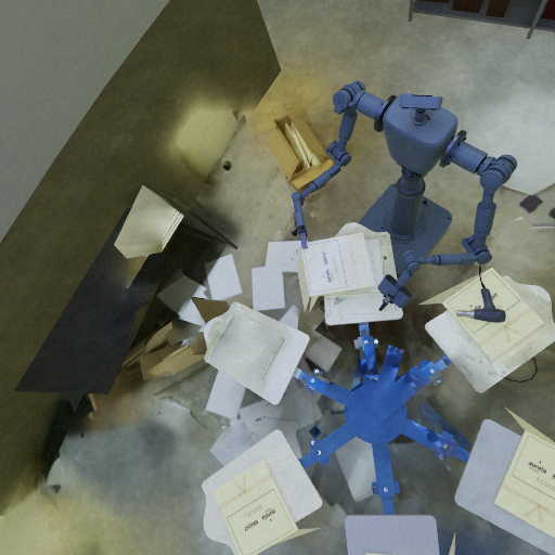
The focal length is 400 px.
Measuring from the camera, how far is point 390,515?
1.758 meters

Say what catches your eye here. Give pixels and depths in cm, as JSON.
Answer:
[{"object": "beige printed box", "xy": [518, 317], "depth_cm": 186.8}, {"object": "gift box", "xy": [340, 258], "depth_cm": 206.2}, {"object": "hot air blower", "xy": [489, 317], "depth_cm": 184.2}, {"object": "blank white paper sheet", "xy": [267, 287], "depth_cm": 317.8}]

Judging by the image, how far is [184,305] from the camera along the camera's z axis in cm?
328.8

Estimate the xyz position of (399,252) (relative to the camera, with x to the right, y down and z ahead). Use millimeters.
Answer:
(821, -171, 2683)

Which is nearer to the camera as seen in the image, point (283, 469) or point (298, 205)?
point (283, 469)

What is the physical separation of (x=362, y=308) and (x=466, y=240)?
597mm

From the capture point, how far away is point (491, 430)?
1768mm

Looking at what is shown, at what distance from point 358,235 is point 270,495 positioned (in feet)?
4.392

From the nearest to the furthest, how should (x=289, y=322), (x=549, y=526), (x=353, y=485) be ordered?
(x=549, y=526)
(x=353, y=485)
(x=289, y=322)

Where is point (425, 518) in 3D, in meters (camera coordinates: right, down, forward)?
(0.640, 1.043, 1.724)

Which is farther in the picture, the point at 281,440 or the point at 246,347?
the point at 246,347

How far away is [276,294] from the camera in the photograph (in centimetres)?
314.5

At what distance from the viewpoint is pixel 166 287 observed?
337.2 centimetres

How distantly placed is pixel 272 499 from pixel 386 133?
1.763 metres

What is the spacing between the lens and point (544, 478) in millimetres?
1666

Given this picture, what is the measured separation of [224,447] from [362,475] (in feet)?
3.213

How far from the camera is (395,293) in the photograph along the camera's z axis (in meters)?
1.890

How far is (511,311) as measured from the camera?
1.882 meters
